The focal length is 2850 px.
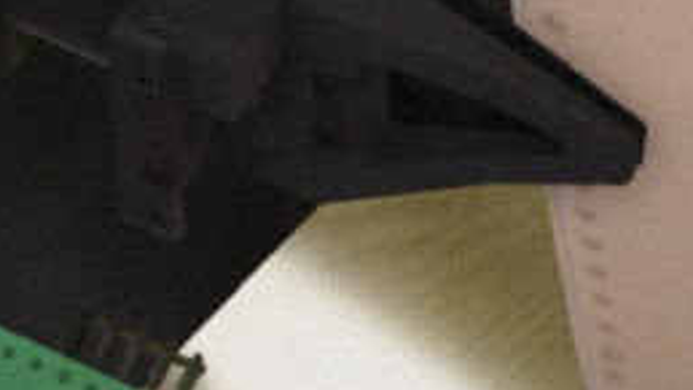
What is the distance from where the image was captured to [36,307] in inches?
54.63

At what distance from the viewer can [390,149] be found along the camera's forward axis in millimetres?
638

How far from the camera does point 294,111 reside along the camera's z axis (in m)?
0.62

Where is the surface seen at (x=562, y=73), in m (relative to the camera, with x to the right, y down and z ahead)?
(0.046, -0.026, 0.613)

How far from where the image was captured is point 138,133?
61.4cm

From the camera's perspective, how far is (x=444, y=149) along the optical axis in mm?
632

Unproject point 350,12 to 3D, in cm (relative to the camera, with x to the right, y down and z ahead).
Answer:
(0.1, -3.8, 59.9)

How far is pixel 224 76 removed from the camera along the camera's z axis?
0.59 metres

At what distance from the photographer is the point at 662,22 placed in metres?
0.59

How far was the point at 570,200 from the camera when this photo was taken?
643mm

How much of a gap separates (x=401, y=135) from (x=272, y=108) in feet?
0.10

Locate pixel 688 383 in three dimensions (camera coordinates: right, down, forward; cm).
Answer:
(8.0, 4.4, 66.9)

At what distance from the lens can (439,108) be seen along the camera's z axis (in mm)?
646
